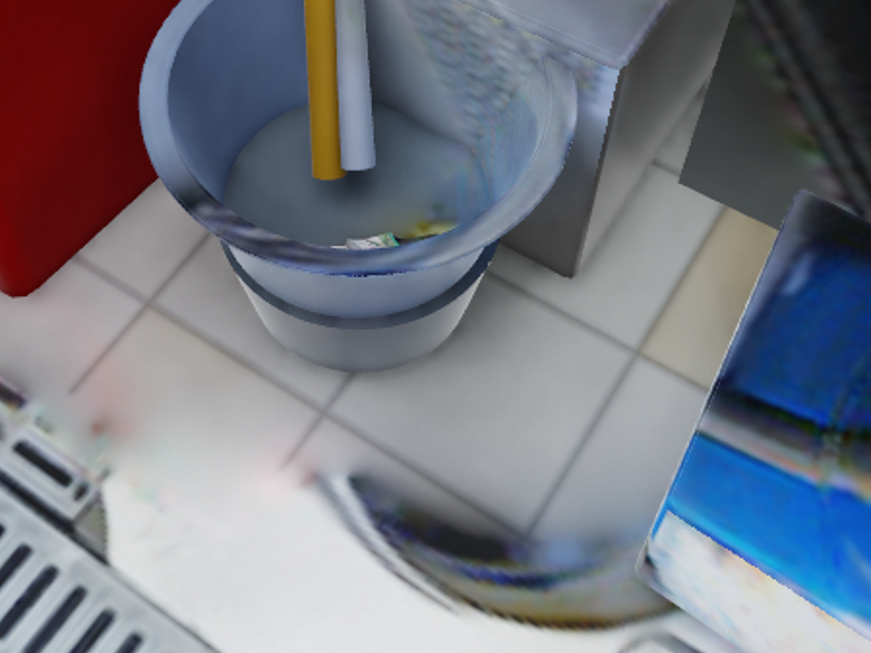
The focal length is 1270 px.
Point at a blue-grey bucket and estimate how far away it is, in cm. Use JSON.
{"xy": [242, 171], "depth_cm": 109.5}
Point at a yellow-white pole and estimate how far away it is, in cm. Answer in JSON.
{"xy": [320, 35], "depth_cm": 99.3}
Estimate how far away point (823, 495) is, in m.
0.872
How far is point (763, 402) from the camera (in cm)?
91.6
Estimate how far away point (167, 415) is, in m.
1.084
